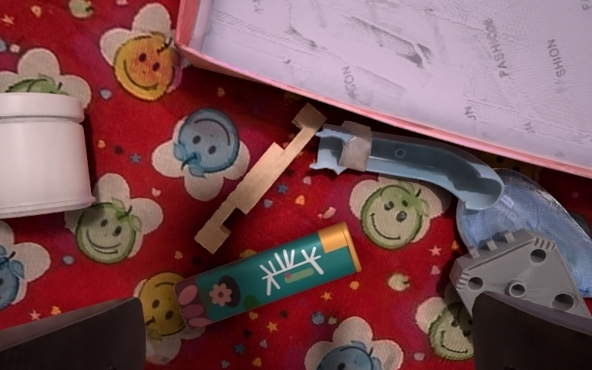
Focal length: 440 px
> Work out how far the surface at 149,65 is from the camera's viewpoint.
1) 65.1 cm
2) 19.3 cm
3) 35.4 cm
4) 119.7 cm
2
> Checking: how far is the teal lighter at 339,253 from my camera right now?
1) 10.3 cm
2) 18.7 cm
2
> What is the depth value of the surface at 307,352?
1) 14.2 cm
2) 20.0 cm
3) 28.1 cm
2
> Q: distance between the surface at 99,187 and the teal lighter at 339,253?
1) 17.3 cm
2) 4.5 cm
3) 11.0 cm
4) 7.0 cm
3
